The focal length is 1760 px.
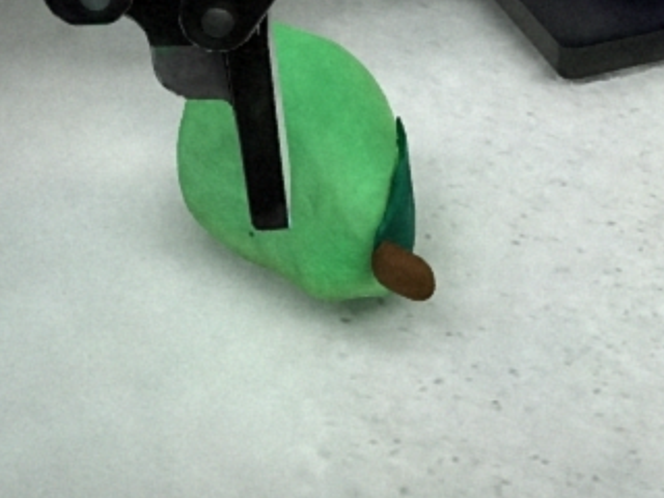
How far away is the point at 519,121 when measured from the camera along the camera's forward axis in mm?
573

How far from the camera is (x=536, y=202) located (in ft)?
1.764

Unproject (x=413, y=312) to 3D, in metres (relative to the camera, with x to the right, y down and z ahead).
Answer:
(0.023, 0.018, 0.498)

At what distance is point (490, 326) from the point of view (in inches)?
19.37

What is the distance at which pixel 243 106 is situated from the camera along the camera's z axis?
0.961 feet

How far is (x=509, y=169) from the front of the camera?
55.2 centimetres

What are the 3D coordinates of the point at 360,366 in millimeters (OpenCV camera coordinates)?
(8, 32, 481)

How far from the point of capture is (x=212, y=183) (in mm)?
498

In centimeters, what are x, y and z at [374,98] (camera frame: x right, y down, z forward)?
(1.2, -4.2, 49.5)

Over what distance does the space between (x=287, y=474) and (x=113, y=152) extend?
156mm

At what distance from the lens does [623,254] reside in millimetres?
516

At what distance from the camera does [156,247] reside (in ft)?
1.726

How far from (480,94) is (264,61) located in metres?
0.305

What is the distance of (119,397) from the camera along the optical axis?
0.475 metres
